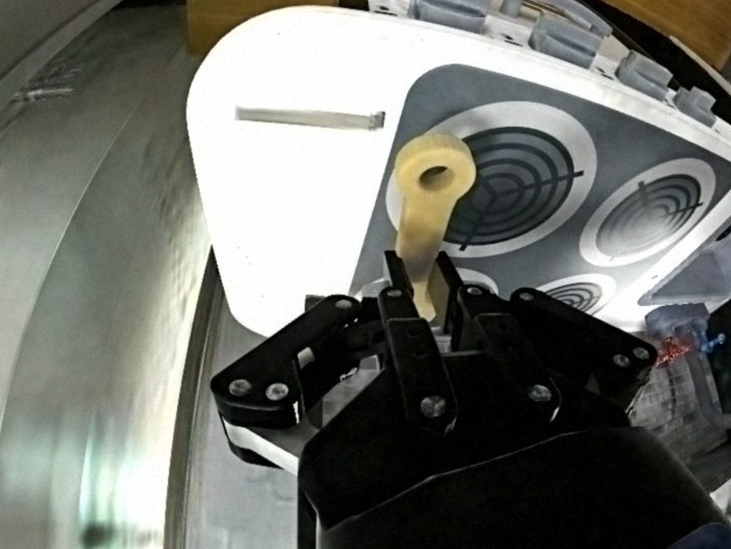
Estimate the camera's range to the wooden spoon @ (420,249).
Answer: approximately 6.2 inches
Estimate how far from the lens the point at (311,360) is.
Answer: approximately 4.2 inches
Give the depth of the faucet @ (696,364) relative to the camera.
Answer: approximately 12.7 inches
Could you check which is nearer to the camera, the point at (591,455) or the point at (496,226)?
Answer: the point at (591,455)
the depth at the point at (313,447)?
Answer: approximately 2.9 inches
Any idea how far the wooden spoon @ (420,249) is from the faucet @ (696,364)?
Answer: approximately 16.8 inches
Tell me how far into the scene the point at (492,447) sits, measured from the camera.
Answer: approximately 2.9 inches
